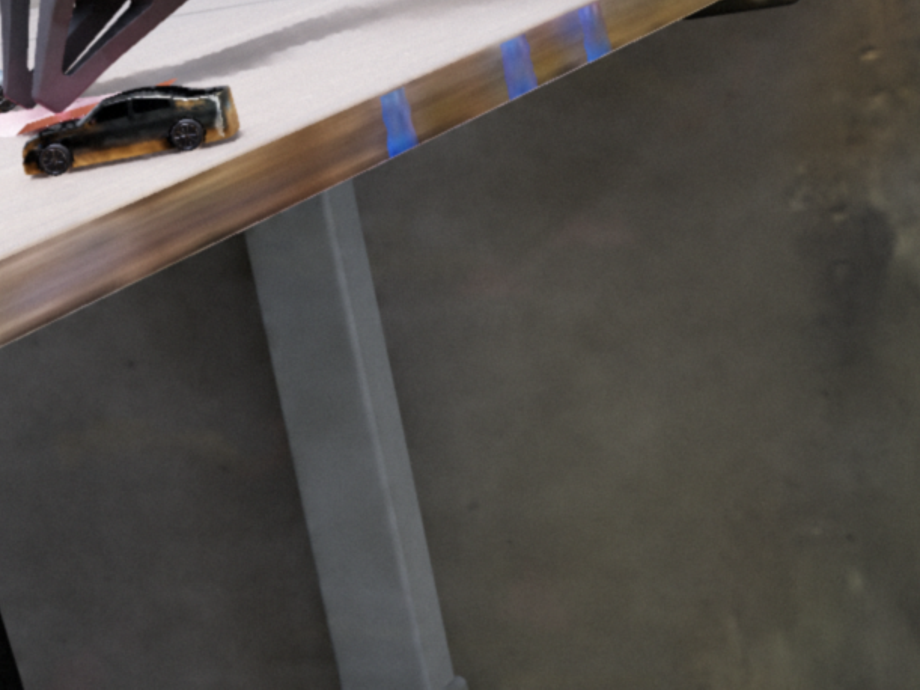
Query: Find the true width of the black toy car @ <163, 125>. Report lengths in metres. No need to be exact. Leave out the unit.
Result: 0.02
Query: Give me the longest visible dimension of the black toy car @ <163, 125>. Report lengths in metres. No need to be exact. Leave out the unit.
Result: 0.07
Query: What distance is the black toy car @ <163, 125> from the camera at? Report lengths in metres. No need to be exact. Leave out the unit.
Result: 0.86
